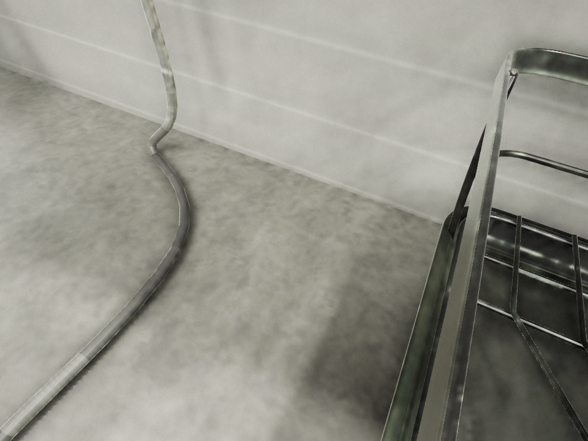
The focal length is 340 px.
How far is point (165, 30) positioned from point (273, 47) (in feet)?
0.289

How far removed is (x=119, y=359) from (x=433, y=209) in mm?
213

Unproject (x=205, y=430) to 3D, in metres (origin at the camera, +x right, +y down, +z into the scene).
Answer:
(-0.038, 0.091, 0.148)

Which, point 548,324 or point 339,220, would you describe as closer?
point 548,324

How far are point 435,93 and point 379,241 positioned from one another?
9.7 cm

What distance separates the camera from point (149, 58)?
0.272 meters

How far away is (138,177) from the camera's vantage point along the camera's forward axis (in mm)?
262

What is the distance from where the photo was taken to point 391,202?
25.5cm

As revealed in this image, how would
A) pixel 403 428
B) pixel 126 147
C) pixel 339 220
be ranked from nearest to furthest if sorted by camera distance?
pixel 403 428 → pixel 339 220 → pixel 126 147

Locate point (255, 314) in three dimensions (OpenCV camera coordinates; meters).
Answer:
(-0.021, 0.052, 0.188)

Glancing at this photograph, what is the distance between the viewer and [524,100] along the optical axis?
0.580 ft

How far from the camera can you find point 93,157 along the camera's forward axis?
0.274 m

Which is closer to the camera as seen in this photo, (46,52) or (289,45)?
(289,45)

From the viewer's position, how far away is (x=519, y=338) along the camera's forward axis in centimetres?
15.6

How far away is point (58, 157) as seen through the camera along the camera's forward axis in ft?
0.889

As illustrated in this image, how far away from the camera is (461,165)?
213mm
